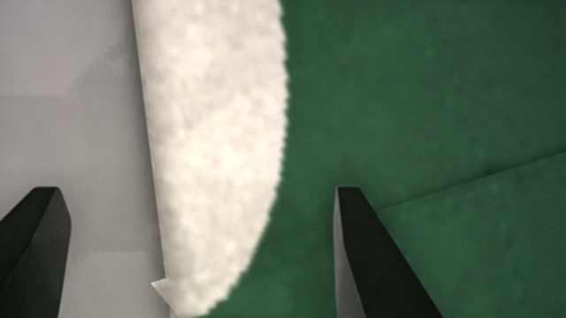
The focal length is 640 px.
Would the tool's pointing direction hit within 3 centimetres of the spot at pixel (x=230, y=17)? yes
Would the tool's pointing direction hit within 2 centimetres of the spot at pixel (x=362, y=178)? no
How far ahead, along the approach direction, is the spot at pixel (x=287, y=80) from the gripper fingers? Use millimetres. Something like 27 millimetres.
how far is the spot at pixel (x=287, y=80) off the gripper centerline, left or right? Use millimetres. I'd say 14 millimetres right.
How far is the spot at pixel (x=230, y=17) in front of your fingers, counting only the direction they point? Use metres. 0.033 metres ahead.
